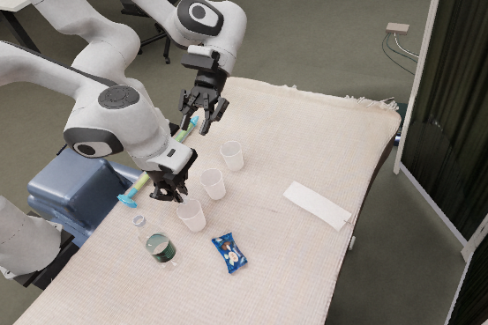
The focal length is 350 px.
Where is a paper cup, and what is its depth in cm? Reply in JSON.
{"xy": [217, 184], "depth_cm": 101.2}
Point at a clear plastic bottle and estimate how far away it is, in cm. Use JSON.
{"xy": [161, 243], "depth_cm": 83.7}
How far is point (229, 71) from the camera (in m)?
0.898
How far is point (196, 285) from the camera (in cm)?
90.2
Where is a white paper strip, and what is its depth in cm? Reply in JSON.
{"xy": [304, 201], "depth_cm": 102.8}
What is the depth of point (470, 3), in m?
1.088
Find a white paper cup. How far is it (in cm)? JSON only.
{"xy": [233, 163], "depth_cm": 110.0}
